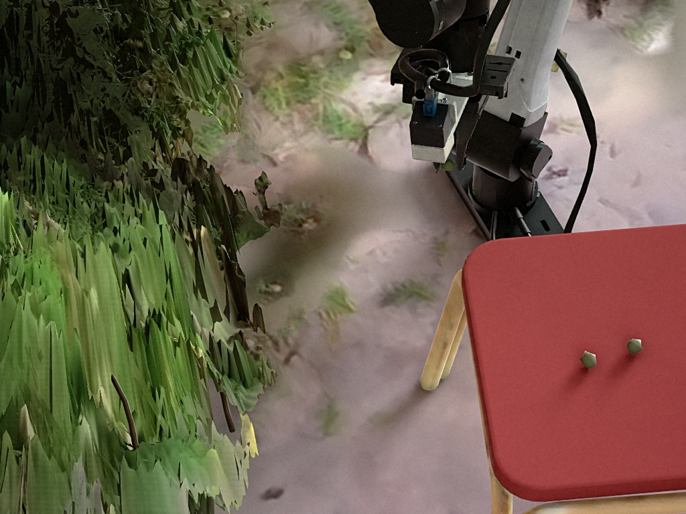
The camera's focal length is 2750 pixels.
Euclidean pixel (340, 282)–the green foliage at (87, 396): 0.40 m
the green foliage at (87, 396) camera distance: 2.41 m
pixel (117, 302) depth: 2.47 m
lens-to-pixel (340, 282) distance: 2.74 m
lens-to-pixel (524, 357) distance: 2.37 m
viewer distance to pixel (575, 462): 2.30 m
